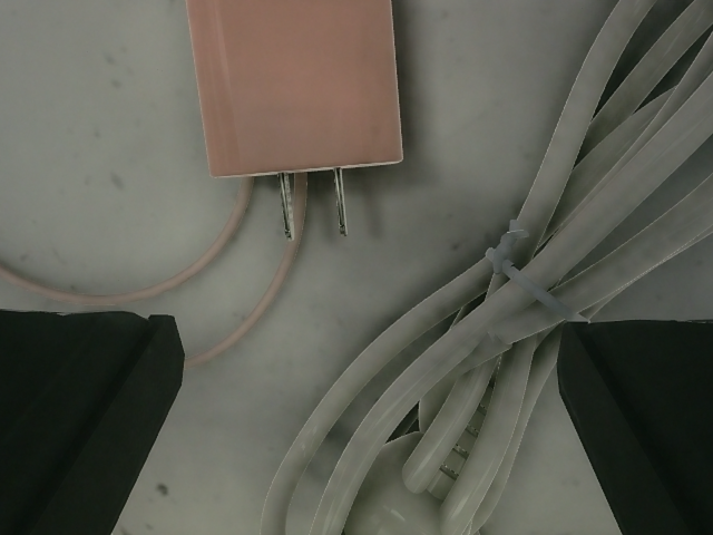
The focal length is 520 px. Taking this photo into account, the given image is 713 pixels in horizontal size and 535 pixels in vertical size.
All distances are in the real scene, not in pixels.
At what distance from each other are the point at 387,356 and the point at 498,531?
6.8 cm

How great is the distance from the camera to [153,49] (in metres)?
0.141

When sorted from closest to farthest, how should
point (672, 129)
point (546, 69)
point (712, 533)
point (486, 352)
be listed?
point (712, 533)
point (672, 129)
point (486, 352)
point (546, 69)

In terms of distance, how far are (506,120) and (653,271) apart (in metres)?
0.052

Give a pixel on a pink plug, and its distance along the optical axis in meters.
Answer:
[335, 54], 0.104 meters

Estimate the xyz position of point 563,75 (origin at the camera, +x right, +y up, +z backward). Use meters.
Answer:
(0.049, 0.046, -0.122)

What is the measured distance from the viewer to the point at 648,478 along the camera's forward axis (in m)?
0.062

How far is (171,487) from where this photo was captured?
6.55 inches

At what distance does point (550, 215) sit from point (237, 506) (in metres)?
0.127

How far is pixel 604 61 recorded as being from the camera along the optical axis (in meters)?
0.107

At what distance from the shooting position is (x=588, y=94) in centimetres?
10.7

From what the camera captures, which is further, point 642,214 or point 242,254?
point 242,254

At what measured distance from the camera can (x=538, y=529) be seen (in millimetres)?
145

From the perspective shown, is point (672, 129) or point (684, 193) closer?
point (672, 129)

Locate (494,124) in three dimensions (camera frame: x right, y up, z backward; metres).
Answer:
(0.034, 0.035, -0.128)

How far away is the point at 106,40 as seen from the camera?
143 millimetres

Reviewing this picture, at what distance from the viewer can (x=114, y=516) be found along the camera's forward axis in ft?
0.239

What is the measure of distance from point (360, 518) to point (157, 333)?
5.6 centimetres
